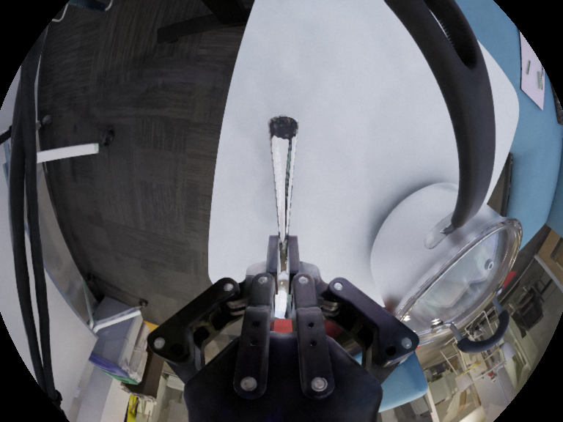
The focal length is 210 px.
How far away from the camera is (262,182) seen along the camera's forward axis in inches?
7.21

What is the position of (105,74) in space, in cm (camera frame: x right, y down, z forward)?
(-79.7, -62.1, 54.0)

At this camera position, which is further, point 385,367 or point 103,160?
point 103,160

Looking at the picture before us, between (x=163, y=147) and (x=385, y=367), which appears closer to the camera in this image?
(x=385, y=367)

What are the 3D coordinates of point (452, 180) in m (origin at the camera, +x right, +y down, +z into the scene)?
(0.199, -0.035, 0.180)

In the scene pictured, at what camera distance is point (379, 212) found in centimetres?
20.0

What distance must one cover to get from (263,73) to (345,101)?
0.229 ft

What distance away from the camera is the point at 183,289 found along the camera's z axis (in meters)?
1.20

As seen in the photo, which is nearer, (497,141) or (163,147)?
(497,141)

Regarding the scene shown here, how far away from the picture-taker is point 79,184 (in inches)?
31.41

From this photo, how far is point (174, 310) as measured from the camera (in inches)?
53.15

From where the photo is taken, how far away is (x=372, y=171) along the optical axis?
178 millimetres

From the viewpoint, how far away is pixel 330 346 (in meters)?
0.07

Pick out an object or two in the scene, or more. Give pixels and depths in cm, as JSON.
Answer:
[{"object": "black handled steel pot", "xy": [436, 214], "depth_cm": 13.8}, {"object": "silver spoon", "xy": [283, 130], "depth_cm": 10.8}]

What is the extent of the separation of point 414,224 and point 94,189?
1.35 m

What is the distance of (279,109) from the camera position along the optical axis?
0.15 metres

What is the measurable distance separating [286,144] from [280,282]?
0.12 meters

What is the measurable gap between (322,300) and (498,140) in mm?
300
